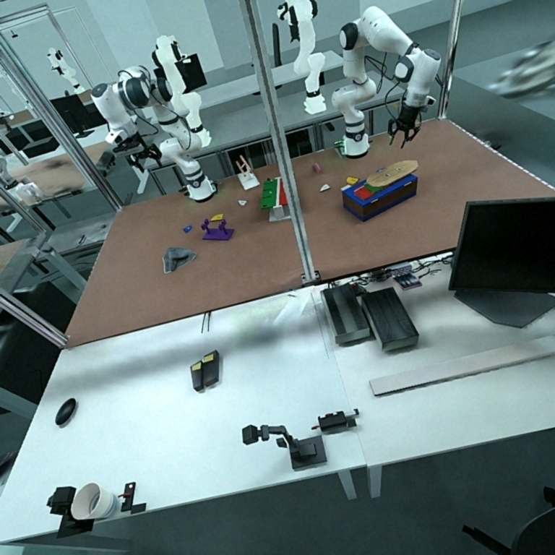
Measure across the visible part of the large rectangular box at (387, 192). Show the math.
Physical size ≈ 37.8 cm
Opposite edges: (344, 207), (417, 182)
Size in pixels = sqrt((417 - 344)^2 + (207 - 182)^2) = 77 px
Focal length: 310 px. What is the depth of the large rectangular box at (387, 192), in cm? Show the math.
Distance from the camera = focal length * physical size / size in pixels = 310 * 37.8 / 77 = 152.2 cm
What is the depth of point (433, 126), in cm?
204.4
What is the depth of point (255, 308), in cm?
135.5
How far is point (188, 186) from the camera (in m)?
2.016
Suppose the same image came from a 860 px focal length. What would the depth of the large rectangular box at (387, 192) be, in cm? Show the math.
Distance from the camera = focal length * physical size / size in pixels = 860 * 37.8 / 77 = 422.2 cm
